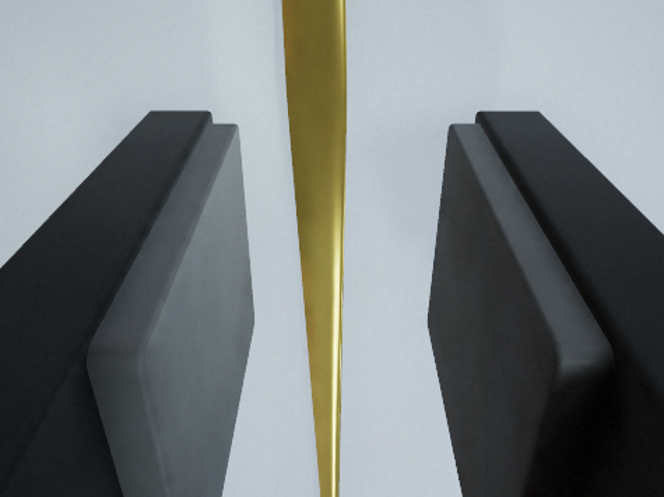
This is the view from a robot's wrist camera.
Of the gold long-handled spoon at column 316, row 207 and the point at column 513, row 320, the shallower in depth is the point at column 513, row 320.
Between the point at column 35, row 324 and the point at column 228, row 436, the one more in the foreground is the point at column 35, row 324.
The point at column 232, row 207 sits 5.8 centimetres from the camera.
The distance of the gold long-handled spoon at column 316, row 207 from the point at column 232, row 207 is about 1.7 centimetres.
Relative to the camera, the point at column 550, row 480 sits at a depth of 3.6 centimetres.
